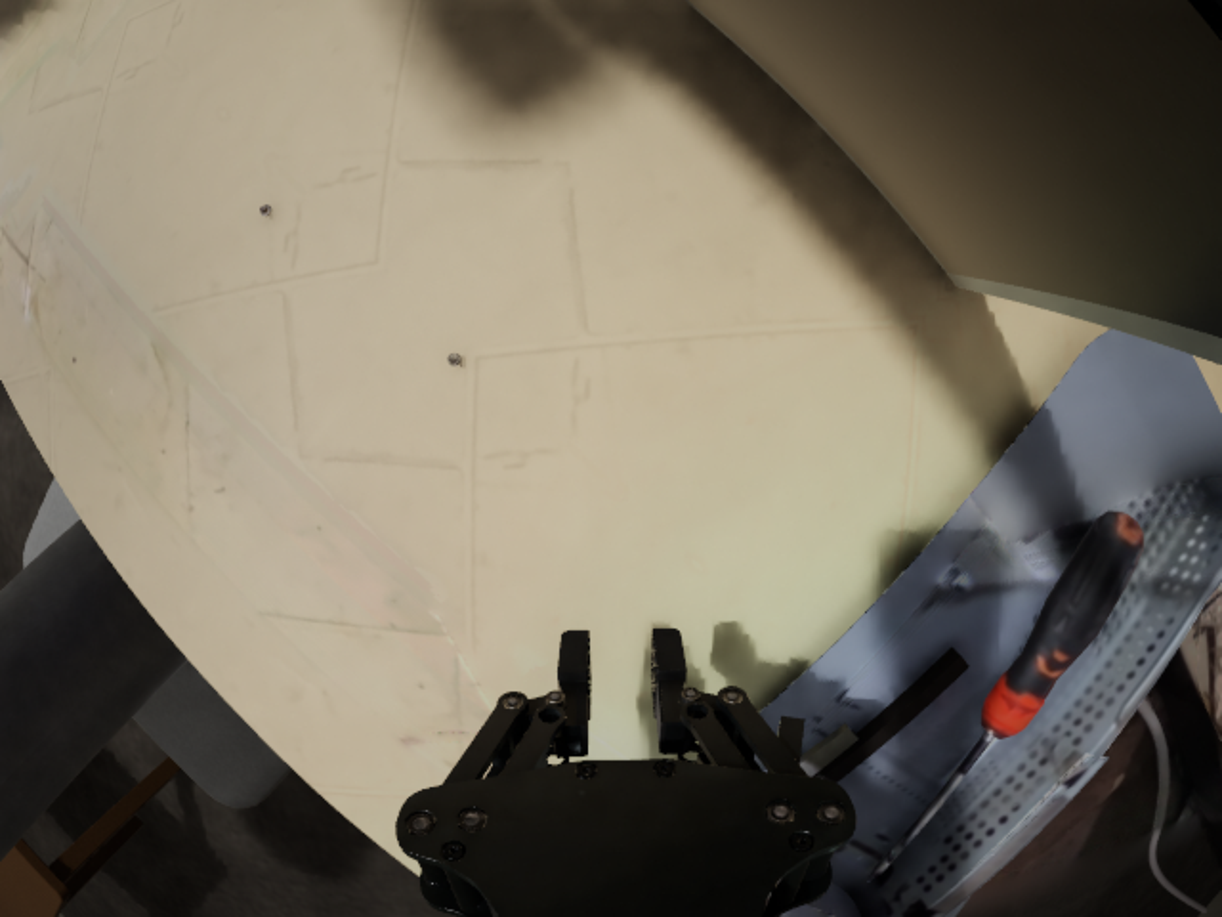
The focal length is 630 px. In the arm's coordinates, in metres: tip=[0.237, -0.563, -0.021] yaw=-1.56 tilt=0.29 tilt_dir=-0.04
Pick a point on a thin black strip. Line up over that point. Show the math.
Thin black strip: at (833, 765)
Going straight down, the gripper lands at: (615, 597)
Offset right in the image ≈ 0.085 m
Offset up in the image ≈ -0.072 m
Image right, in the arm's axes = (cos(yaw), sin(yaw)) = (cos(-1.56), sin(-1.56)) = (0.011, -1.000)
Image up, in the arm's axes = (-sin(yaw), cos(yaw)) = (1.000, 0.011)
Move = offset right · image right + offset up · image up = 0.085 · (0.011, -1.000) + (-0.072) · (1.000, 0.011) = (-0.071, -0.086) m
Goal = tip + move = (0.237, -0.563) + (-0.071, -0.086) = (0.166, -0.649) m
Length of the move = √((-0.071)² + (-0.086)²) = 0.112 m
Lined up to begin with (within 0.02 m)? 0.112 ≥ 0.02, so no
